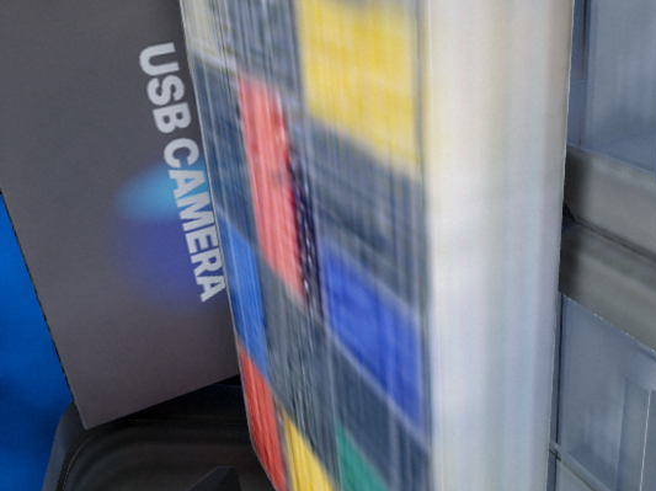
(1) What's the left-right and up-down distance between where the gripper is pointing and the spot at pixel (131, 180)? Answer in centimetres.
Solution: 8.8 left, 0.7 up
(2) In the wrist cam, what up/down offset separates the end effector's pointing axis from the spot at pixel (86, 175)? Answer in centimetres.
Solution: 1.0 up
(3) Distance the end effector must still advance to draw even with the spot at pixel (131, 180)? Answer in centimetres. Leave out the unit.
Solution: 11.0
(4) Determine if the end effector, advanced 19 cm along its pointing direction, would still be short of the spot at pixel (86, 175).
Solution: No
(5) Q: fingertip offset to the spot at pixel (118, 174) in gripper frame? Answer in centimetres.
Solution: 9.0 left, 0.9 up, 10.8 forward
